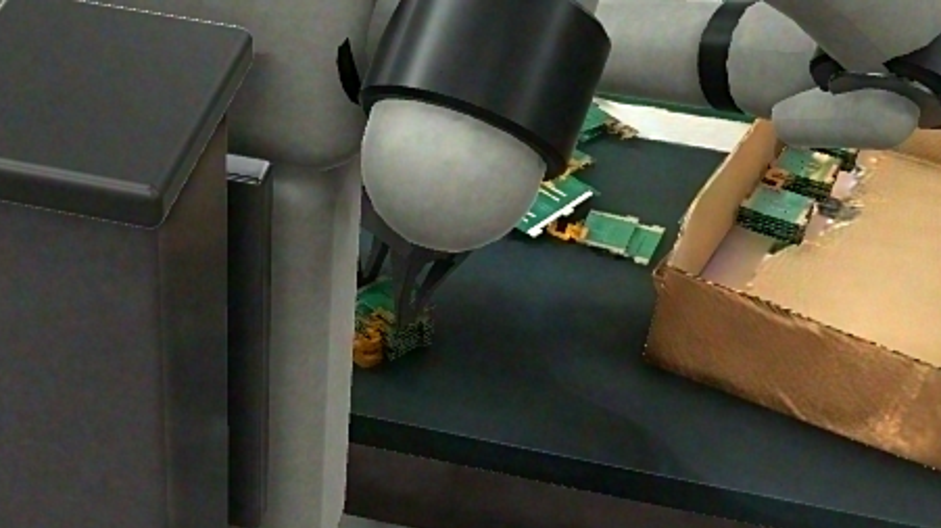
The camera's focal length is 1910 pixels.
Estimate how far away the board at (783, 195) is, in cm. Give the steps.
Real size ≈ 4.6 cm
Edges: (757, 187), (813, 205)
Size in pixels = √((813 - 757)² + (205 - 187)²) = 59 px
Depth = focal length · real size / size in pixels = 1910 · 4.6 / 59 = 148.9 cm
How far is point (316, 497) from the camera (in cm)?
101.2
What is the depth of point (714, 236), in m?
1.47
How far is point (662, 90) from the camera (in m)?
1.12
